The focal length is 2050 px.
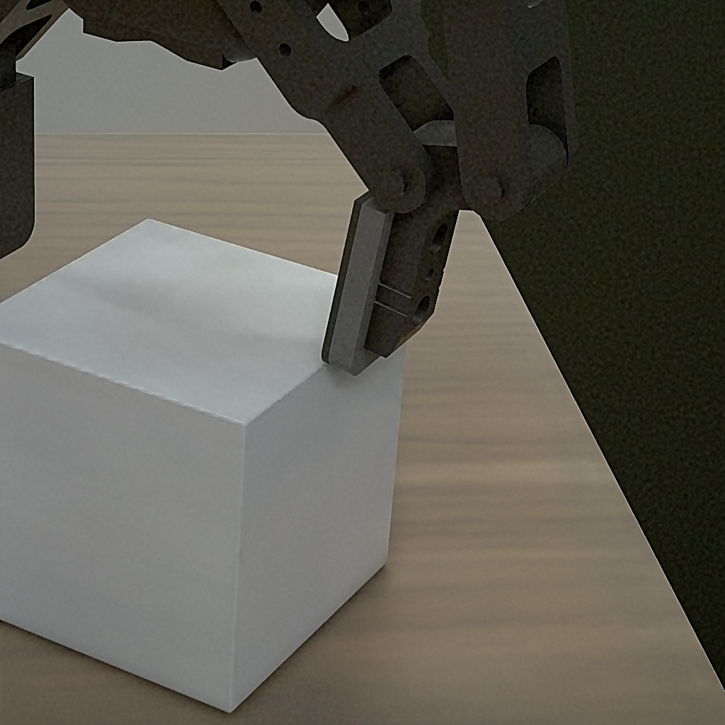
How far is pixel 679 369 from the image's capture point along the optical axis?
1.639 metres

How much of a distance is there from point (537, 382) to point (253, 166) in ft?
0.516

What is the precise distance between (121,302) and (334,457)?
53 mm

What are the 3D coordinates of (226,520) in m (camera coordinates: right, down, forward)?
(-0.025, 0.029, 0.383)

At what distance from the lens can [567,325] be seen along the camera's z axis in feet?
5.249

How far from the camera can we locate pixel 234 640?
1.294 feet

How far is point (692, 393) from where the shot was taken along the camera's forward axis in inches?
65.03

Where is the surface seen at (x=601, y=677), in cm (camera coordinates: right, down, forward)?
(4.9, 6.5, 42.3)

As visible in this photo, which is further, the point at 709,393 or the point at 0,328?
the point at 709,393

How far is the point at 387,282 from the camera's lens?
38.2 cm

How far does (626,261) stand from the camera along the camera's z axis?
1.583 metres

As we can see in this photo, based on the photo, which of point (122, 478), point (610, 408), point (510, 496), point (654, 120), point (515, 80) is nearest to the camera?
point (515, 80)

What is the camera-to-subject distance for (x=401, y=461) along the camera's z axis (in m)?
0.495

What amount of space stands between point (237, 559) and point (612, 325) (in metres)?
1.243

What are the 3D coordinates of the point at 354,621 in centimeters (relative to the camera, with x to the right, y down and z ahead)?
(-0.2, 5.5, 43.4)

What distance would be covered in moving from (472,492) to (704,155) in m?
1.109

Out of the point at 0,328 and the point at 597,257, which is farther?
the point at 597,257

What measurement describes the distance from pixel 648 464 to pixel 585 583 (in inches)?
48.72

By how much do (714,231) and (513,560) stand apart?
1159 millimetres

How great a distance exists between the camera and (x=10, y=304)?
408mm

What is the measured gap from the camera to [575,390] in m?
1.630

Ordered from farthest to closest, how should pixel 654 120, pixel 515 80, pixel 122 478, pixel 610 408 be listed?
pixel 610 408, pixel 654 120, pixel 122 478, pixel 515 80

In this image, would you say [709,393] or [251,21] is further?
[709,393]
